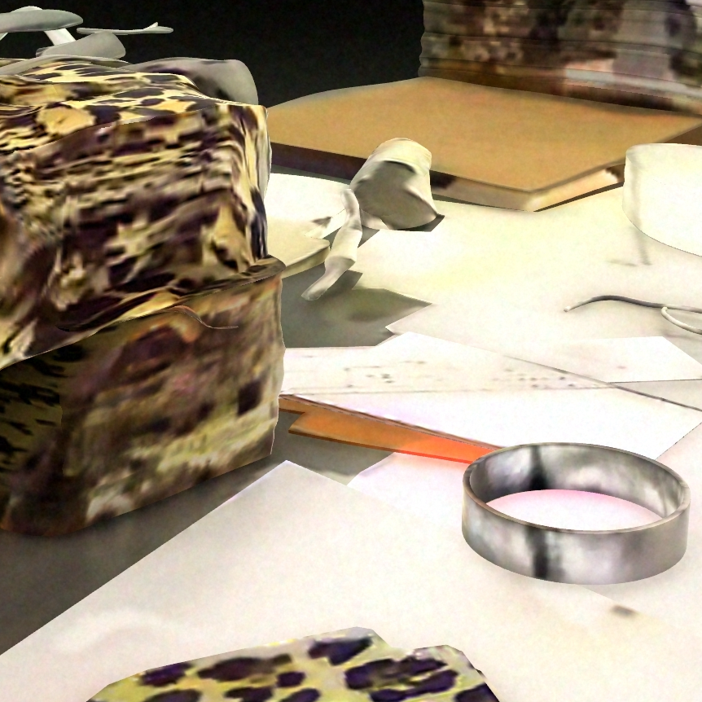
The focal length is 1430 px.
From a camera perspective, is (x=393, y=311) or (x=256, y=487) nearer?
(x=256, y=487)

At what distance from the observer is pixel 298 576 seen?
485 mm

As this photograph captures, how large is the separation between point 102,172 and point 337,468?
0.169 m

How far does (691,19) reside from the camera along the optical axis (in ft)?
3.681

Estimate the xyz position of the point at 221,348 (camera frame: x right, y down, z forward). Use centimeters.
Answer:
(-4.8, -0.1, 53.3)

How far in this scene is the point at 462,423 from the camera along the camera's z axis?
0.603m

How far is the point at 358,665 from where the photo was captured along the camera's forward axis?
1.344 ft

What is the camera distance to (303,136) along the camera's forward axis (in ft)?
3.590

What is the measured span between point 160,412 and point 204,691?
5.83 inches

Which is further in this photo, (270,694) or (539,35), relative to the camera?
(539,35)

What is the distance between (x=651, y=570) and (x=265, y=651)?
0.145m

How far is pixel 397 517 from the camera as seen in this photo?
0.527 m

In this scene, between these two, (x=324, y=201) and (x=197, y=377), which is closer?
(x=197, y=377)

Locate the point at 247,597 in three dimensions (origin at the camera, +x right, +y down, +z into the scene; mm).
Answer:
(-34, 82, 473)

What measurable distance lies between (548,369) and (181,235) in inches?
8.97

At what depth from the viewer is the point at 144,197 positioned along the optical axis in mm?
482

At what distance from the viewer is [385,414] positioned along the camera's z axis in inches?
24.11
